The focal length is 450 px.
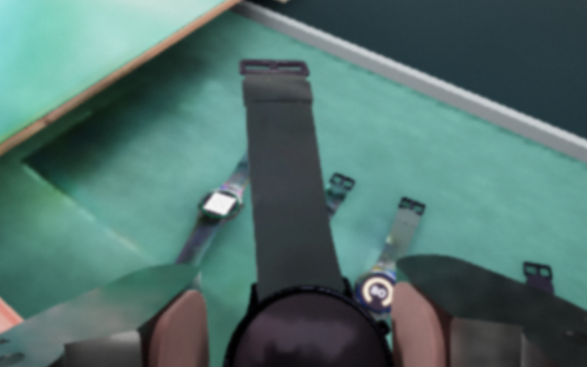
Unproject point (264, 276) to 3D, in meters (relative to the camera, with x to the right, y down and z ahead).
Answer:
(-0.008, 0.025, 0.123)

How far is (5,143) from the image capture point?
43.7cm

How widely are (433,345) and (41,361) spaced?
7.6 centimetres

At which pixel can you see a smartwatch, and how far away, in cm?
(218,206), 45.9 cm

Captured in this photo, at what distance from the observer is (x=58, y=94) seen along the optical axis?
0.47m

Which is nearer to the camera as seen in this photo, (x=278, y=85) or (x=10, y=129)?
(x=278, y=85)

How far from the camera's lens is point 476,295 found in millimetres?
103

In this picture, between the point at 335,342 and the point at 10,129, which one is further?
the point at 10,129

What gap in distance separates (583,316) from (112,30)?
0.57 meters

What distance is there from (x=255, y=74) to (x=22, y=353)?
110mm

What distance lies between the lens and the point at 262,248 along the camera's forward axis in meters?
0.13

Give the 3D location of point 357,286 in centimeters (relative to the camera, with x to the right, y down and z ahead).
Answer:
(5.7, 9.3, 40.6)

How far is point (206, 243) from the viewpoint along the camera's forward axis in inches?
17.14

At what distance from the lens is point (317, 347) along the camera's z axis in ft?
0.38

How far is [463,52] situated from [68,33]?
491 millimetres

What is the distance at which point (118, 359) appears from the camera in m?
0.09

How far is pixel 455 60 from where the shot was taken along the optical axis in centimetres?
58.3

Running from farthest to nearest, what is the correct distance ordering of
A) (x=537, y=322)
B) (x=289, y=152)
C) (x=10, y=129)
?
1. (x=10, y=129)
2. (x=289, y=152)
3. (x=537, y=322)
